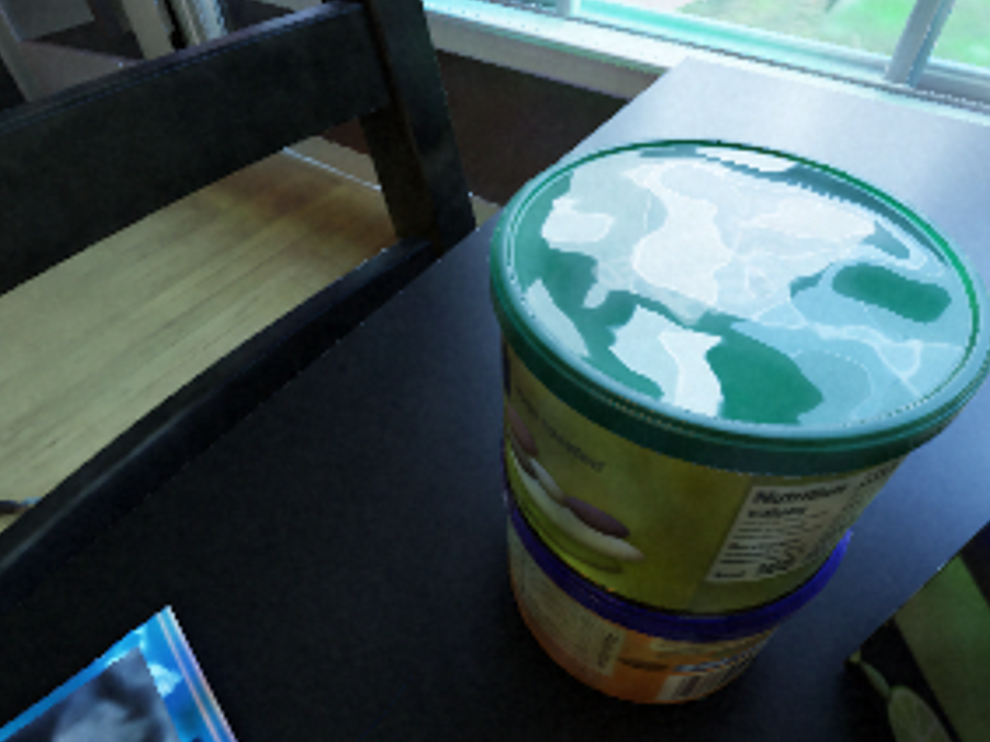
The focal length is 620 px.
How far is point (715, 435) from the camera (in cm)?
8.4
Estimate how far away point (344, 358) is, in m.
0.268
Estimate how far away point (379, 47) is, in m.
0.297
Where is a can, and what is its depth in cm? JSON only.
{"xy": [739, 565], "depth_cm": 11.1}
